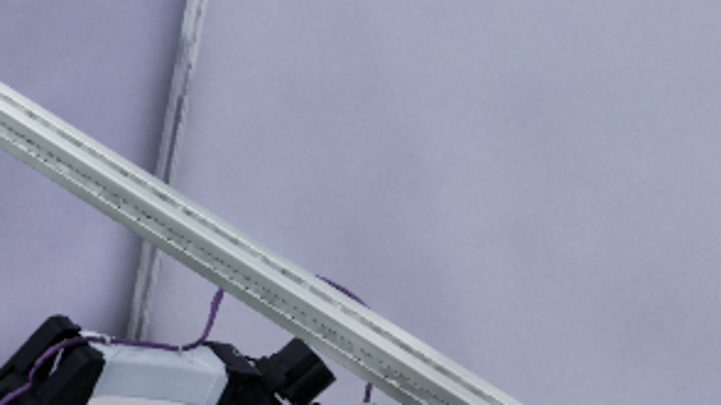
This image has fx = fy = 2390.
what is distance of the spot at pixel [28, 241] to the camera
In metres, please.

The spot at pixel [28, 241] sits about 3.00 metres away.

Depth check: which is nearer the camera, the spot at pixel [64, 141] or the spot at pixel [393, 42]?

Going with the spot at pixel [64, 141].

camera to the spot at pixel [707, 224] distance pls
In metres, please.

Close to 2.63 metres.

So how far away from us is the spot at pixel [55, 65] in this picture? In metres, please.

Close to 2.89 metres.

Let me know the depth of the spot at pixel [420, 47]. In metres, please.

Estimated at 2.83 metres.

Report the depth value at the spot at pixel [570, 185]. In metres, please.

Around 2.74 metres.

How far would I have to move to get from the spot at pixel [420, 47] to the spot at pixel [707, 224] in a straight line? In metres, please.

Approximately 0.42 metres.

